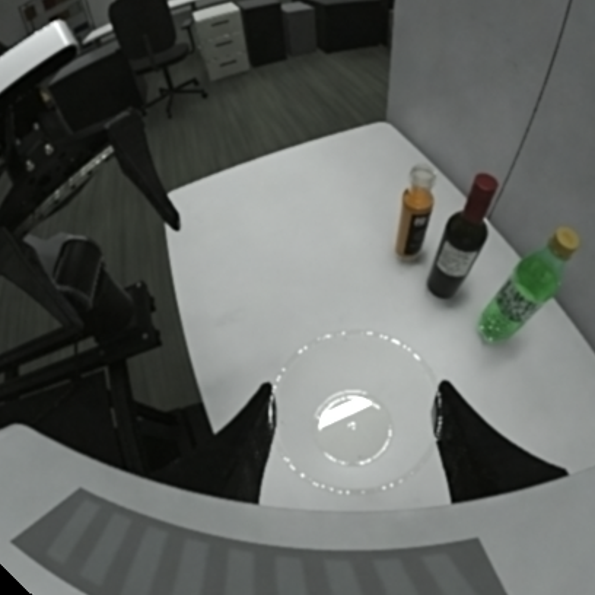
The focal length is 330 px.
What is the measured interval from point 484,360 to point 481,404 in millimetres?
70

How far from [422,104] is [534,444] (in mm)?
685

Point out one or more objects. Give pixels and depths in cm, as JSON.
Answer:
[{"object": "dark wine bottle", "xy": [451, 277], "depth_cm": 43.7}, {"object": "transparent cup", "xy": [347, 411], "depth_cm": 21.5}, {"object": "green soda bottle", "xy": [506, 308], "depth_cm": 35.7}, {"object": "orange juice bottle", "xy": [416, 225], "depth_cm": 45.6}]

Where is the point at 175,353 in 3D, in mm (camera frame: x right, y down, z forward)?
(-522, 252, 1342)

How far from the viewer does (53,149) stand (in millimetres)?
146

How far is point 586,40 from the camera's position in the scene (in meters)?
0.182

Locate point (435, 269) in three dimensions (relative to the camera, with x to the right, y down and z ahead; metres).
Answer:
(0.204, -0.038, 0.455)

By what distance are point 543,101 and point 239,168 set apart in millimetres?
632

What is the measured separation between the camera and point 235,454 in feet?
0.324

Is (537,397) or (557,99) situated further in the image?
(537,397)

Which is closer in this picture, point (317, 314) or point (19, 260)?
point (19, 260)

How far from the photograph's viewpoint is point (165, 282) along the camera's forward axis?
4.991 ft

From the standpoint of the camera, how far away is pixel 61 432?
1.569 ft

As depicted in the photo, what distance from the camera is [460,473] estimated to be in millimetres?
98

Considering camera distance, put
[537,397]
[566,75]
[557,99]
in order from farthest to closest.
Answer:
[537,397] > [557,99] > [566,75]

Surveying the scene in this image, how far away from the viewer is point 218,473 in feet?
0.290

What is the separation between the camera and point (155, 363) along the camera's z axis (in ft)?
4.364

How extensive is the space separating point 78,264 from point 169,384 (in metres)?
1.011
